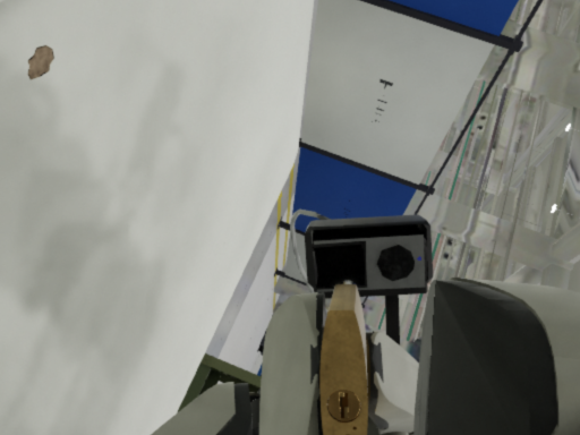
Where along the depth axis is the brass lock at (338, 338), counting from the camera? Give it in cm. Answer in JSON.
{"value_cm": 12.6}
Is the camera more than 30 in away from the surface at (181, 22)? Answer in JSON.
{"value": false}
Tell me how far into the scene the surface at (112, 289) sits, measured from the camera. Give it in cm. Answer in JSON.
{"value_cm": 33.5}
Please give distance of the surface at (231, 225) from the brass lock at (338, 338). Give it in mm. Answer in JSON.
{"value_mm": 466}
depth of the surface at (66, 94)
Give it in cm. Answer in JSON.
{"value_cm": 21.7}
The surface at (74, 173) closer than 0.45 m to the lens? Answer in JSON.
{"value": true}
